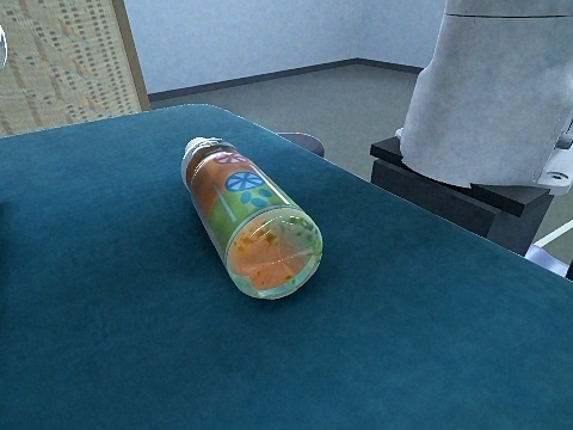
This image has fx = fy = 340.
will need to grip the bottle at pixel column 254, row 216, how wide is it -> 5.7 centimetres
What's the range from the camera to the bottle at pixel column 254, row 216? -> 19.4 centimetres
